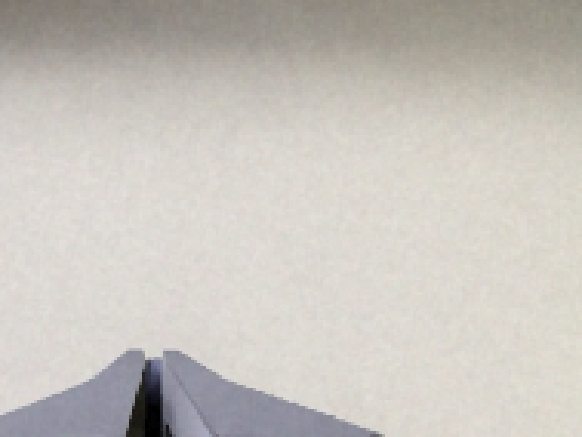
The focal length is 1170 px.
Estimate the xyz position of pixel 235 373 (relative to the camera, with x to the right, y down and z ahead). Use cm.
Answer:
(-1.2, 3.4, 25.8)

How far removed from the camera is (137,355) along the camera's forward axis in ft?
0.61

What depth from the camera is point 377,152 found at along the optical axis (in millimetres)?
275

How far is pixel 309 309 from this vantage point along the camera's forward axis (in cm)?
26.4

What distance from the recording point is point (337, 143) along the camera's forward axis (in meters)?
0.28

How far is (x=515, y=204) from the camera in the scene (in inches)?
10.83

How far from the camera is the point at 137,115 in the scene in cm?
27.3

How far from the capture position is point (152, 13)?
280 millimetres

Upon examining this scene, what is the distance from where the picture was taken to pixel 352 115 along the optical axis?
27.7 centimetres

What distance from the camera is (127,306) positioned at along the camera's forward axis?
0.26 metres

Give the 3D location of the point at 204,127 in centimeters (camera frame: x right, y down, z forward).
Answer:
(-2.0, -2.1, 27.3)
